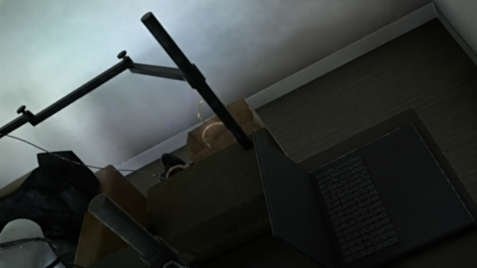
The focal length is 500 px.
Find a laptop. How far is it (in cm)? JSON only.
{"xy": [383, 178], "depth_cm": 126.1}
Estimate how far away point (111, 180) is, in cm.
214.4
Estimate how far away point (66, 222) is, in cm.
208.2
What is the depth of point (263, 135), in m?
1.429
